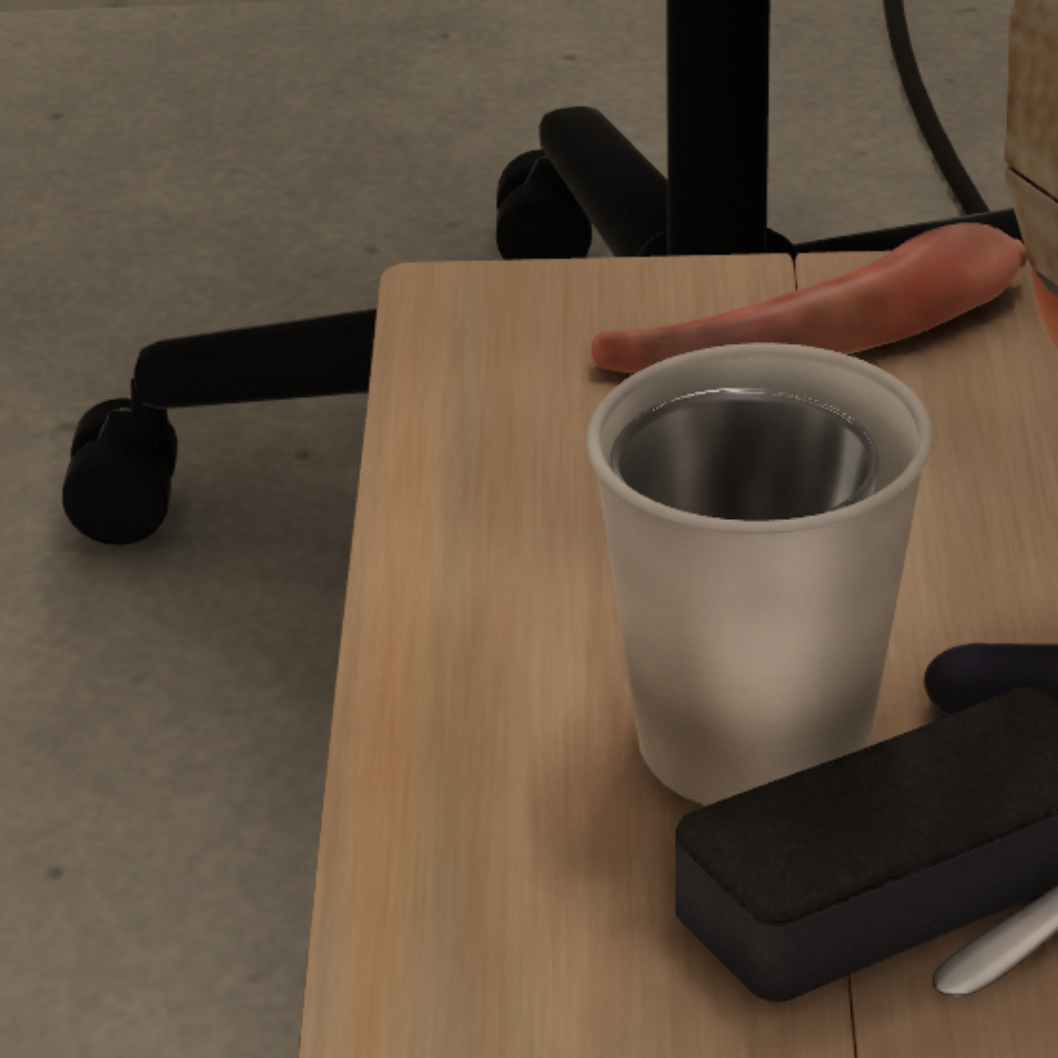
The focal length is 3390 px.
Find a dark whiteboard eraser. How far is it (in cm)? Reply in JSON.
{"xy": [1009, 796], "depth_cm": 90.5}
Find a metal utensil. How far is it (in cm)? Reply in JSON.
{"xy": [984, 954], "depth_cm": 89.7}
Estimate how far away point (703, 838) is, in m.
0.899
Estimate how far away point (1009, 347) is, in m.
1.155
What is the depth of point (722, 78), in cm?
170.5
